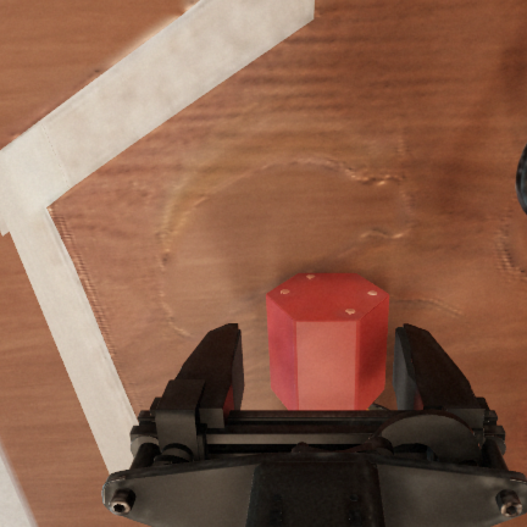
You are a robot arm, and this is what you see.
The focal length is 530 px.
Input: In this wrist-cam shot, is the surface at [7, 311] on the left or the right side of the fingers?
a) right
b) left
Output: b
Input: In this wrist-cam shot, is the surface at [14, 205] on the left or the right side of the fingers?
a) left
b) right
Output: a
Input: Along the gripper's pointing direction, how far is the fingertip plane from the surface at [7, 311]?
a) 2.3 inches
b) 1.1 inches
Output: b
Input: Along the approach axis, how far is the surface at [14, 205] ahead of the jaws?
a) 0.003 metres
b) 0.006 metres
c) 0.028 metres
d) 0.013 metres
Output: c
